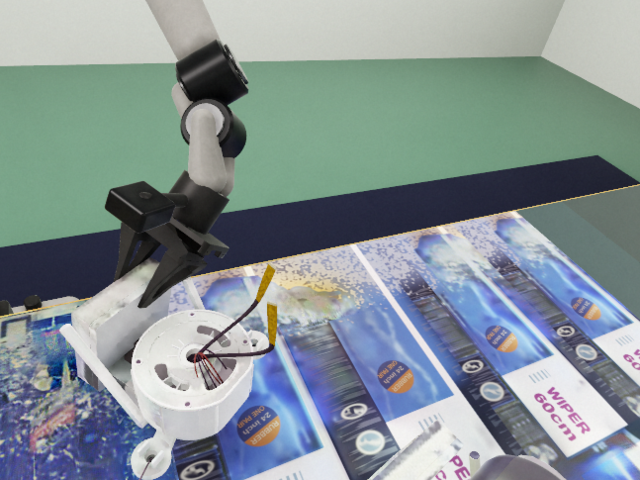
Prompt: What's the depth of the spot at pixel <98, 235> in this frame?
[A] 274.5 centimeters [B] 409.8 centimeters [C] 611.8 centimeters [D] 183.9 centimeters
Response: D

Prompt: Please compute the straight-line distance between the white housing at <184, 405> and the yellow tipped cable at <266, 283>.
[A] 7.0 centimeters [B] 13.8 centimeters
Response: B

Prompt: Which is further into the scene, the spot at pixel <416, 221> or the white housing at <184, 405>?
[A] the spot at pixel <416, 221> [B] the white housing at <184, 405>
Response: A

Prompt: Taking depth into account, what's the distance between the spot at pixel <167, 252> and the spot at pixel <98, 235>?
[A] 155.3 centimeters [B] 90.5 centimeters [C] 52.8 centimeters
Response: A

